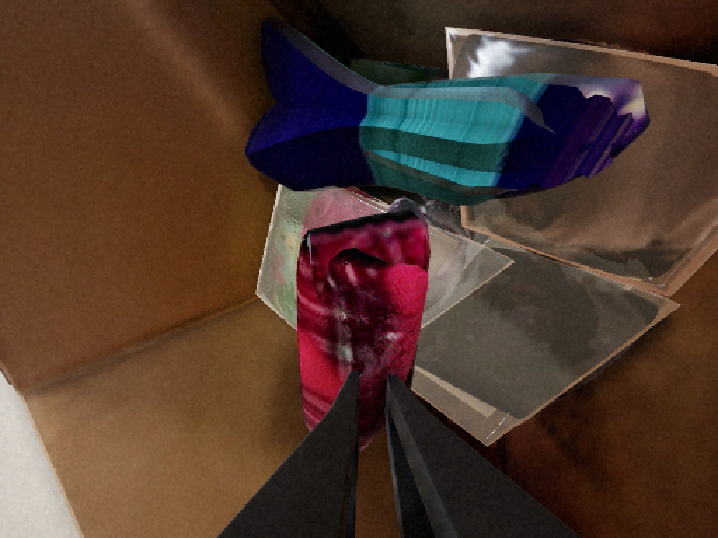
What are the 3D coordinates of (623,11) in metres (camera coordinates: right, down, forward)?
(0.125, -0.121, 0.104)

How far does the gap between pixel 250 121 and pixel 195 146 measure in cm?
4.9

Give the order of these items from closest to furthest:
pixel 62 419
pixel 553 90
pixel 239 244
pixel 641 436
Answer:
pixel 553 90
pixel 641 436
pixel 62 419
pixel 239 244

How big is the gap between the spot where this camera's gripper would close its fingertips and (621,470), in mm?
156

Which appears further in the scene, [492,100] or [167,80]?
[167,80]

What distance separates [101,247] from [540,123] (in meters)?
0.247

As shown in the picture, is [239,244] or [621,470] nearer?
[621,470]

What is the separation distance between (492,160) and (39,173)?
0.723ft

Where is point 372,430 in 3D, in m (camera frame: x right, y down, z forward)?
(0.005, 0.063, 0.085)

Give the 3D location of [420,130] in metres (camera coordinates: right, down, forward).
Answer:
(0.027, -0.061, 0.098)

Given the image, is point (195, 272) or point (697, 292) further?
point (195, 272)

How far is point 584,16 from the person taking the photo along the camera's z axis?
11.2cm

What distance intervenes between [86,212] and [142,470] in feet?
0.533

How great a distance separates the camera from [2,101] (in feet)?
0.323

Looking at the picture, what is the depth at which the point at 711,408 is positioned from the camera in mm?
102

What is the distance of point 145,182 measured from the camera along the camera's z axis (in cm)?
14.9

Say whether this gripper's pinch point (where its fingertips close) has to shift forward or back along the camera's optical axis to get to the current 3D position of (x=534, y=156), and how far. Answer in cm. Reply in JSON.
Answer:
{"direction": "back", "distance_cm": 1.9}

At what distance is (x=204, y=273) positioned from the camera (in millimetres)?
216

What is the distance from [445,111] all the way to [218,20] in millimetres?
165

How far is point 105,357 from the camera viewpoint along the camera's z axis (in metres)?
0.181

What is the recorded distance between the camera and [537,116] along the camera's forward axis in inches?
2.95

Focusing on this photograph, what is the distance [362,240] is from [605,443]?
0.656 feet

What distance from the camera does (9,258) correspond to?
0.393 ft

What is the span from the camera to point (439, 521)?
0.036 meters

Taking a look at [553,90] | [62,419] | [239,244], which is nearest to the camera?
[553,90]

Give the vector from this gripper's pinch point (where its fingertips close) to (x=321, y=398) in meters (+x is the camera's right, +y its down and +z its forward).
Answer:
(-0.024, 0.016, 0.013)

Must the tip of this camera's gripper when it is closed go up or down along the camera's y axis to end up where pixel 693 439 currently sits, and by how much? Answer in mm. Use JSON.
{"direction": "down", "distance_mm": 31}
